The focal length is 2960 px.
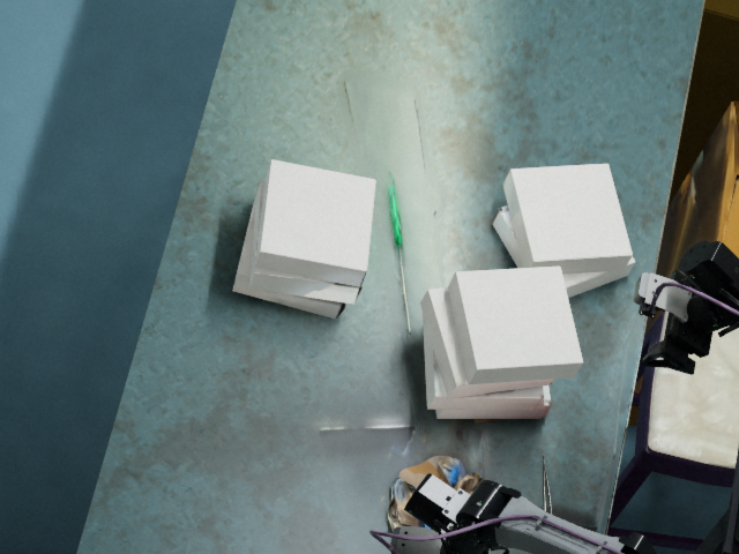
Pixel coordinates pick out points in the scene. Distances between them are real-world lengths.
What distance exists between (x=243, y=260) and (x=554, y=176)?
522 millimetres

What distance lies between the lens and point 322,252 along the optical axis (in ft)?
14.53

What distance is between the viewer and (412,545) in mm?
4276

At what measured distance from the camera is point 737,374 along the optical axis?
16.159 feet

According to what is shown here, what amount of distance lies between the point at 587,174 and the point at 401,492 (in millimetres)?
619

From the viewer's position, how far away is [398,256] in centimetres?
463.0

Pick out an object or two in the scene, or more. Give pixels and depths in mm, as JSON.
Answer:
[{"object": "white box", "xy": [586, 197], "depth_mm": 4645}]

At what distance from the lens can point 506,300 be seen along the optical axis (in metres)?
4.40

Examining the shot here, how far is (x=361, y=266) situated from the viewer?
174.49 inches

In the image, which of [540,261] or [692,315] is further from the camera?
[540,261]

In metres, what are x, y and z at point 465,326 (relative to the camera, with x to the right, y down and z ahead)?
(0.143, 0.073, 4.371)

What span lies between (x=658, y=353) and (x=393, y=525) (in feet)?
1.62

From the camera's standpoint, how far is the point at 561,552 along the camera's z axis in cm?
406.6

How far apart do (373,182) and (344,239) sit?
0.12 m

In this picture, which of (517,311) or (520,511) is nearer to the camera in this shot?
(520,511)

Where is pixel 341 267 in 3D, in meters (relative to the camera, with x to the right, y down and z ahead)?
(-0.042, -0.015, 4.425)

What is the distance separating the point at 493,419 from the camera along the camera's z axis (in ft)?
14.86

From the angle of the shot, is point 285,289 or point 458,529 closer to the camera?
point 458,529
